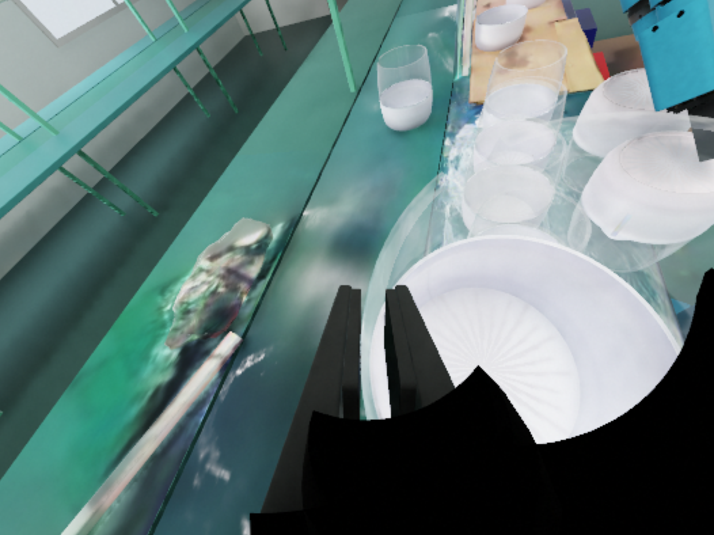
I want to know how far the rounded container at pixel [409, 67] is from the camera.
roughly 723 millimeters
Say the depth of the white oval container at pixel [502, 31].
roughly 906 millimeters
Is it the surface at [105, 497] or the surface at [304, 80] that's farther from the camera?
the surface at [304, 80]
Compute the depth of the surface at [353, 109] in camera coordinates.
roughly 1031 millimeters
Quick one: the surface at [452, 405] nearer the lens than the surface at [288, 406]? Yes or no?
yes
